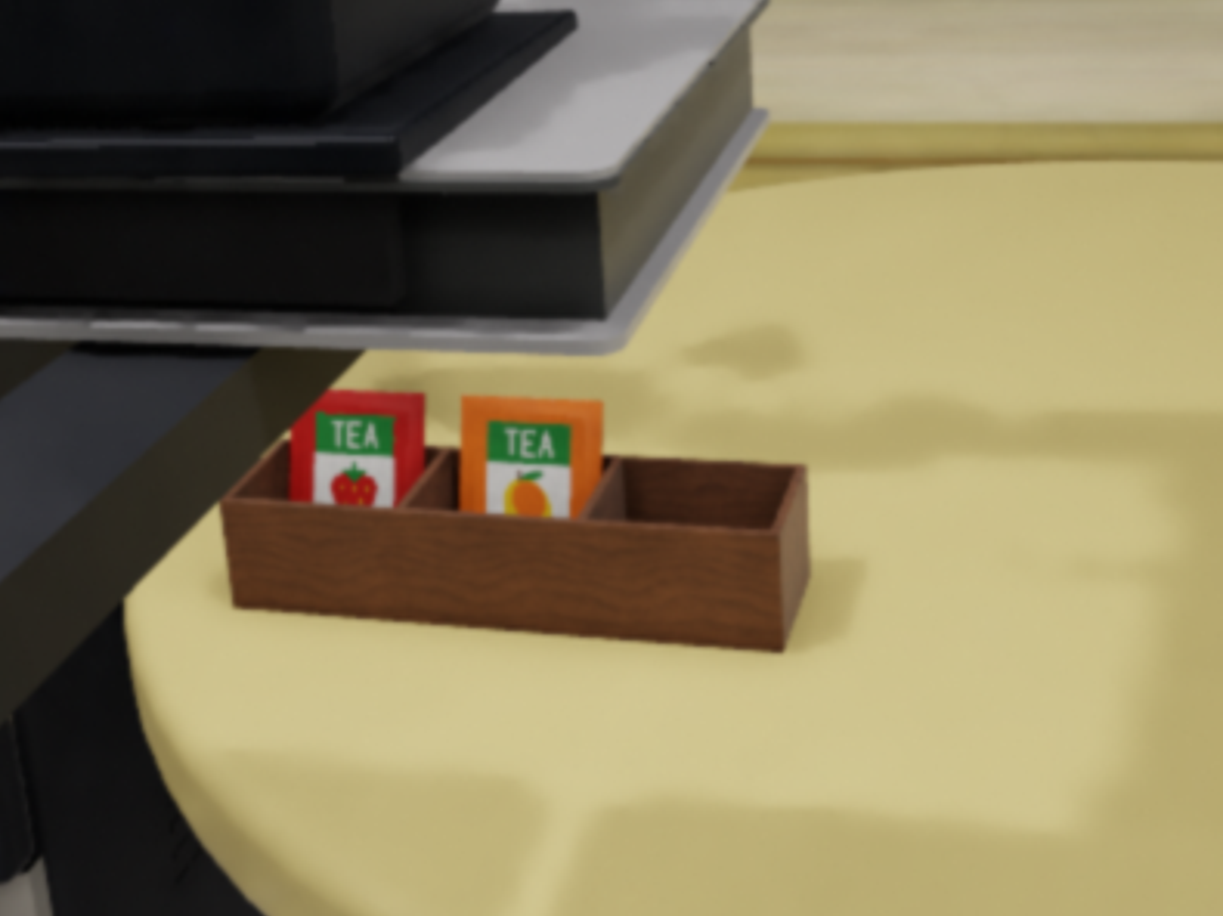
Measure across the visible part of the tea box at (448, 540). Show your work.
Physical size ≈ 24.8 cm
Edge pixels: (222, 529), (810, 559)
Apparent size = √((810 − 222)² + (559 − 529)²) = 589 px
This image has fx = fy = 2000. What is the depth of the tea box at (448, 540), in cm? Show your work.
Depth = focal length × physical size ÷ apparent size = 2000 × 24.8 ÷ 589 = 84.2 cm
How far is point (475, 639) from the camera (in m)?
0.825
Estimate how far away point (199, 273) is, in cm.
38.7
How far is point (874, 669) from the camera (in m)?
0.778
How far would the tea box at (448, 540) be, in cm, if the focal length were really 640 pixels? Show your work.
Depth = focal length × physical size ÷ apparent size = 640 × 24.8 ÷ 589 = 26.9 cm
